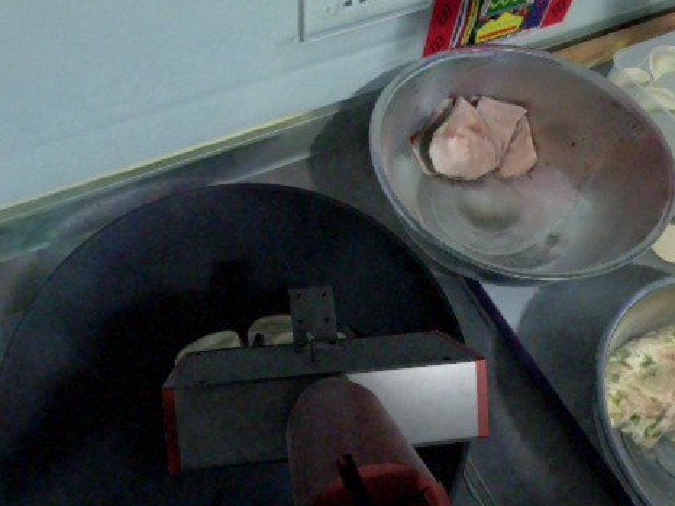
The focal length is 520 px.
**Measure the width of the meat chunk at (448, 154) from the image. (in millimetres) Answer in JSON.**
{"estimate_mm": 73}

**Estimate depth: the raw pink meat at (525, 154). (in millimetres) Answer in JSON.**
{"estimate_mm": 630}

